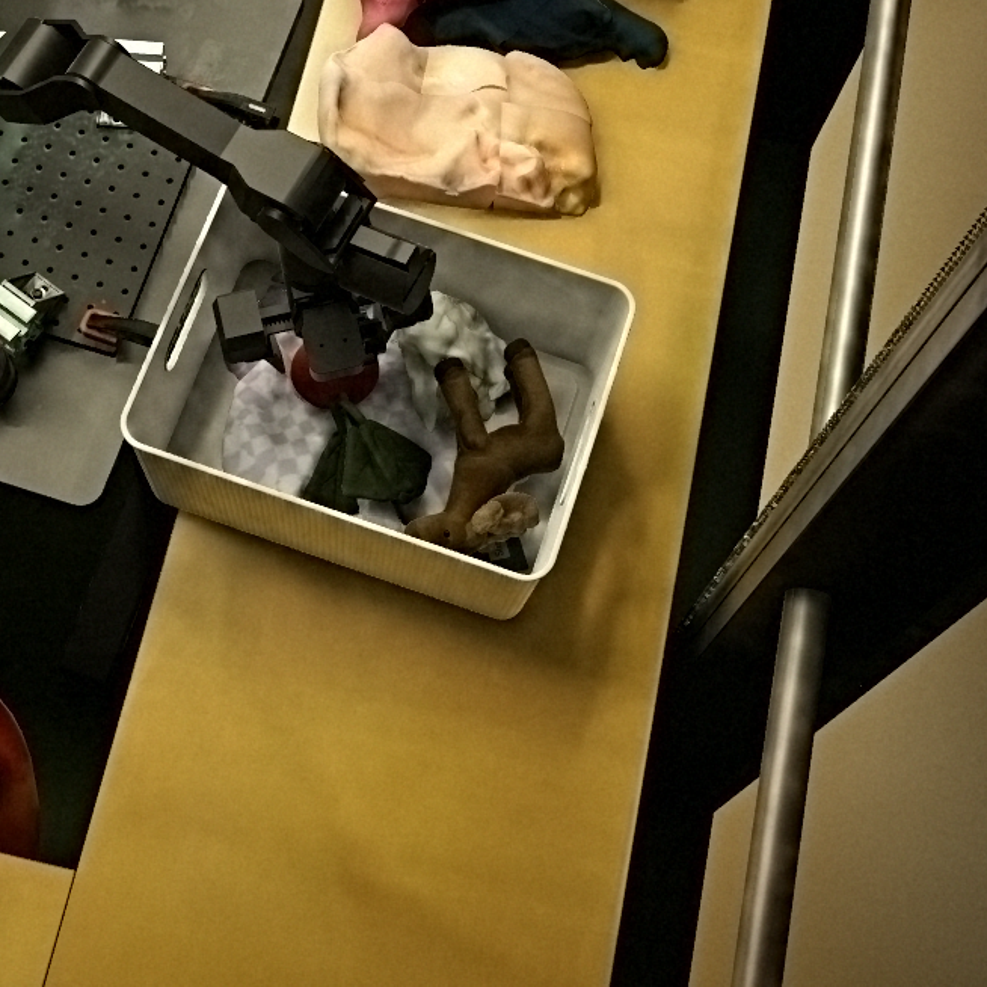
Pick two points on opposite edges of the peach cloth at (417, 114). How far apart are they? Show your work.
Physical size ≈ 27.1 cm
Endpoints: (318, 103), (591, 134)
Apparent size = √((591 - 318)² + (134 - 103)²) = 275 px
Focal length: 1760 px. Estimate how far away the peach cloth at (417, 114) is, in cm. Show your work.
Depth = focal length · physical size / apparent size = 1760 · 27.1 / 275 = 173.4 cm
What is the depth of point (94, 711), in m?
2.299
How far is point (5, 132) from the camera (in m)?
1.739
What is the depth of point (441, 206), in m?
1.745
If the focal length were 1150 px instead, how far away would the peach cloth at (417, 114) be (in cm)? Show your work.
Depth = focal length · physical size / apparent size = 1150 · 27.1 / 275 = 113.3 cm
